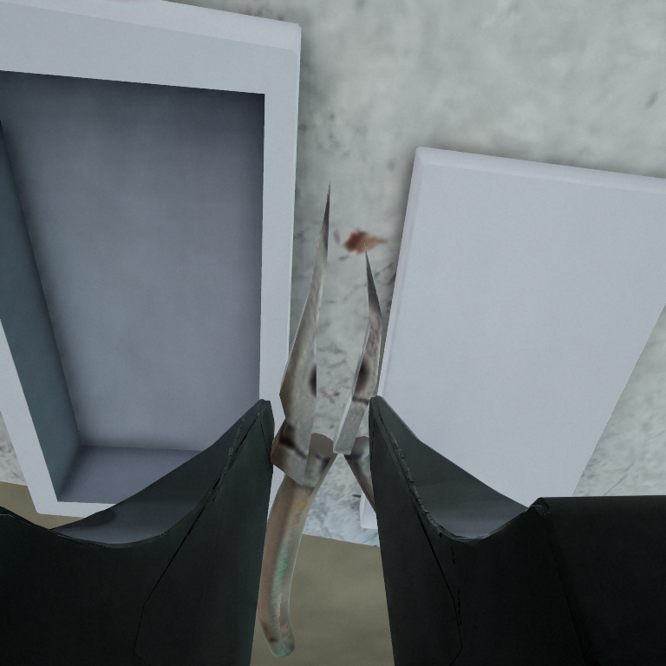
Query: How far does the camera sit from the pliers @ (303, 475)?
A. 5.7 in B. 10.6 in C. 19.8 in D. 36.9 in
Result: A.
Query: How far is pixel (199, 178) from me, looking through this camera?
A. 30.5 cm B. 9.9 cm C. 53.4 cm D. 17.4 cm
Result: D.
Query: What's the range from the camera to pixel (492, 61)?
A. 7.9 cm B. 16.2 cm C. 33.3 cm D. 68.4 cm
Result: B.
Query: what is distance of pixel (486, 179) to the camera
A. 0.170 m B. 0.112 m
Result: A.
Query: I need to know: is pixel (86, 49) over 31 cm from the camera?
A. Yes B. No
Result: B.
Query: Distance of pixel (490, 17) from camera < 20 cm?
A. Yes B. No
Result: A.
